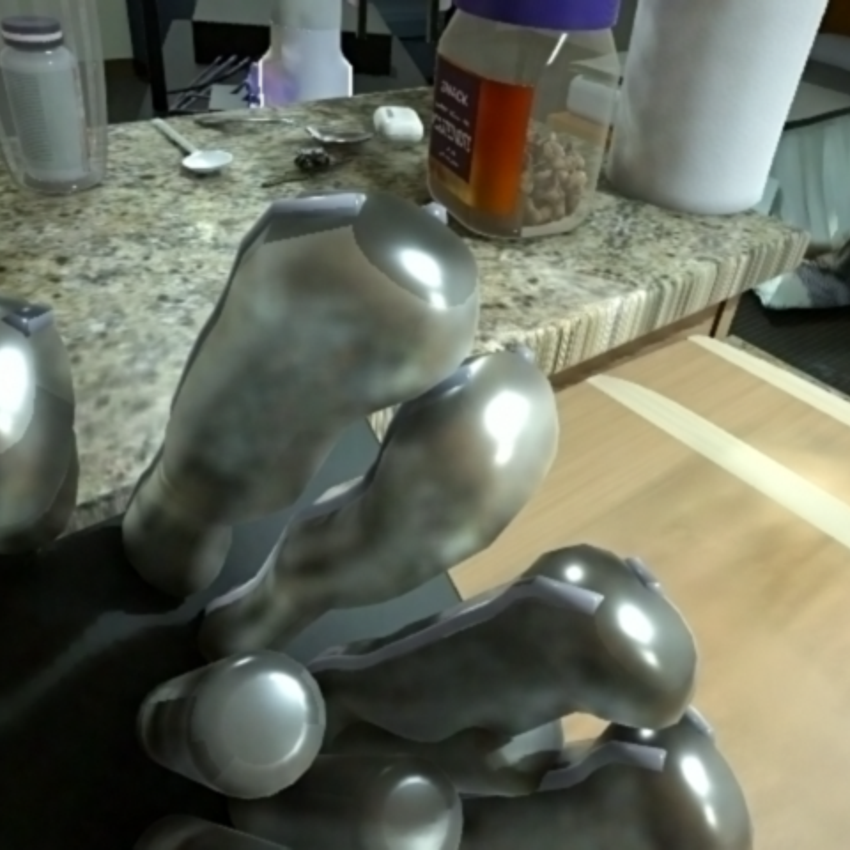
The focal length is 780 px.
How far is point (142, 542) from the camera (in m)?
0.17
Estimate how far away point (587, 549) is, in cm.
9.9
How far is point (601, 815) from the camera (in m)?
0.11
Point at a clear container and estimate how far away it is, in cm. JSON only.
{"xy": [25, 43], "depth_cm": 50.8}
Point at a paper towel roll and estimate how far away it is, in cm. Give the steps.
Position in the image: (749, 57)
Opposite edges: (623, 80), (787, 113)
Apparent size = √((787 - 623)² + (113 - 80)²) = 167 px
Real size ≈ 13.8 cm
Depth = focal length × real size / apparent size = 780 × 13.8 / 167 = 64.5 cm
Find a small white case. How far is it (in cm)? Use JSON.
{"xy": [390, 123], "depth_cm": 73.2}
